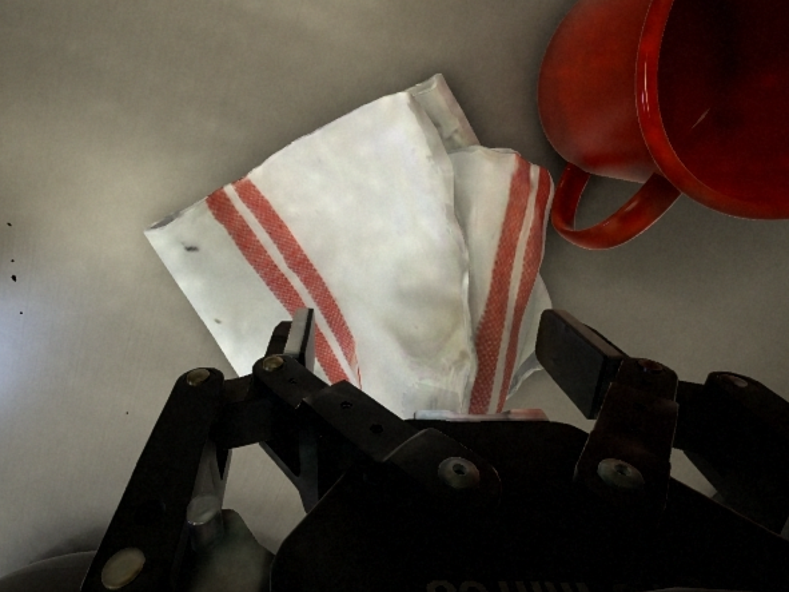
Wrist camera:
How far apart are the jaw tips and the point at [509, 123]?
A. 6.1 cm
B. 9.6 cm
B.
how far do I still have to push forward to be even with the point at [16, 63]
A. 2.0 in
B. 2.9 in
A.
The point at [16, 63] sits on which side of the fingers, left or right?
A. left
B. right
A.
